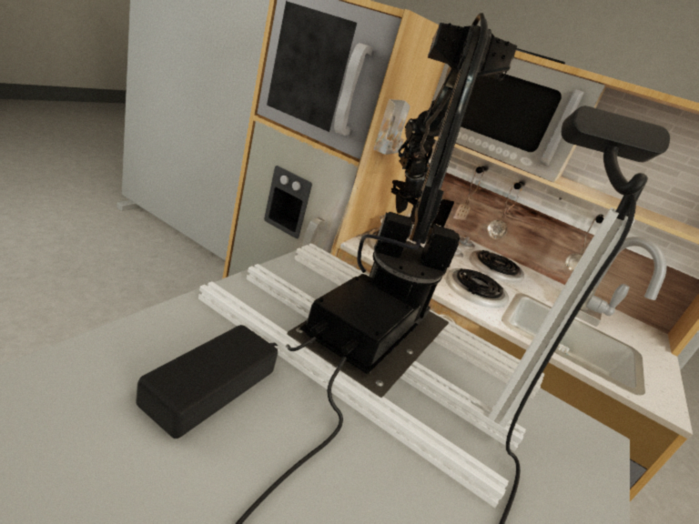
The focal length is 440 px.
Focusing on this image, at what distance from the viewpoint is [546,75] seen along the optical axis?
0.864 m

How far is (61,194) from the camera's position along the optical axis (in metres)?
2.027

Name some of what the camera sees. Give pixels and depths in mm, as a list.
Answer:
- power supply (198,384): 394 mm
- tap spout (656,253): 815 mm
- hanging ladle (490,231): 1096 mm

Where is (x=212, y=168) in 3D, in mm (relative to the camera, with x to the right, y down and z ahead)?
(-543, -369, 1747)

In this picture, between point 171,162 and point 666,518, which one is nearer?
point 666,518

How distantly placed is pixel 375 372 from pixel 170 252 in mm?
1580

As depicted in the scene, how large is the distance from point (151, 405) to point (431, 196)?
376 mm

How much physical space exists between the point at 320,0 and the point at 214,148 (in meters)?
0.995

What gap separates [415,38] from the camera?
0.802m

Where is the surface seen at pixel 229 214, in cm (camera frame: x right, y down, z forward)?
(-47.9, -19.1, 176.3)

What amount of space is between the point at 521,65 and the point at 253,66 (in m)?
0.966

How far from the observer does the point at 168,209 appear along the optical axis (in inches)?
76.99

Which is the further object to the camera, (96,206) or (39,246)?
(96,206)

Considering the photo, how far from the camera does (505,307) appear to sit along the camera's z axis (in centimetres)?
89.7

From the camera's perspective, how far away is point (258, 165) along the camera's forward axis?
102.6 centimetres

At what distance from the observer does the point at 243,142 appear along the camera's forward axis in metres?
1.627

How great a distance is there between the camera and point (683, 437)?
2.299ft

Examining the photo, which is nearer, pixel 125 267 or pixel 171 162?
pixel 125 267
